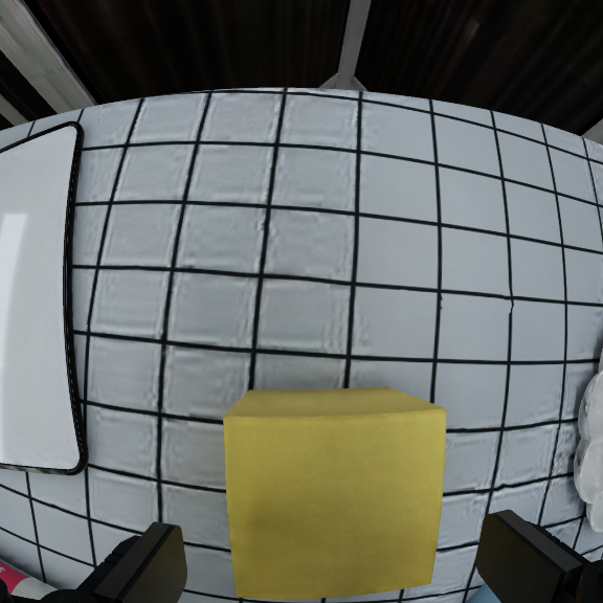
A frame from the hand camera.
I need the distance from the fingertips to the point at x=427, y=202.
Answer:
It measures 17.7 centimeters.
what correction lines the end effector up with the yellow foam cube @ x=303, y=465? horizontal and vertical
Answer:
Move the gripper 0.9 centimeters to the left and 2.2 centimeters up.
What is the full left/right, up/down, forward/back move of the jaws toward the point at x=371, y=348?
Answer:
About 2.6 centimeters to the right, 5.7 centimeters up and 8.8 centimeters forward.
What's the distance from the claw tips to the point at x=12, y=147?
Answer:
30.5 centimeters, roughly.
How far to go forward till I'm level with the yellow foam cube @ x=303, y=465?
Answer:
Looks like 1.5 centimeters.
